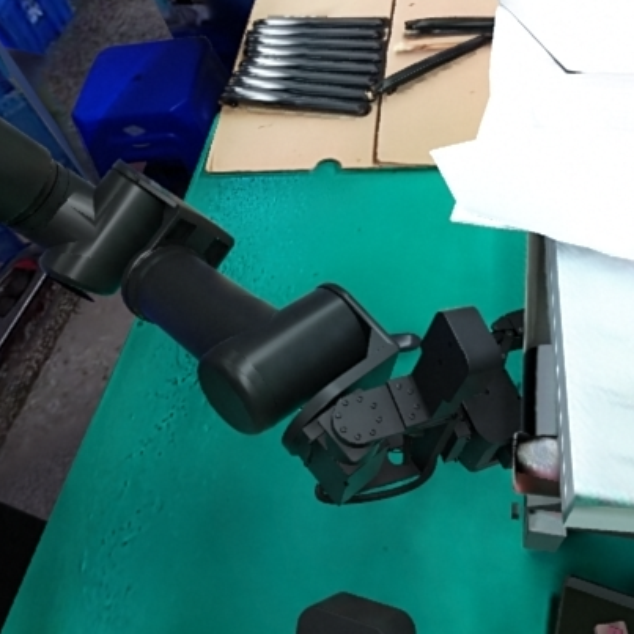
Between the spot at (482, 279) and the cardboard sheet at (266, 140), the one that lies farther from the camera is the cardboard sheet at (266, 140).
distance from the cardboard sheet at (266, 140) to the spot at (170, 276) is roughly 43 cm
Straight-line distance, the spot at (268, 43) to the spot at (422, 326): 60 cm.
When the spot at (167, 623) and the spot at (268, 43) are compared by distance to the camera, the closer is the spot at (167, 623).
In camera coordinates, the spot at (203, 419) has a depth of 77 cm.
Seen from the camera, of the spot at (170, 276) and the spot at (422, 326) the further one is the spot at (422, 326).
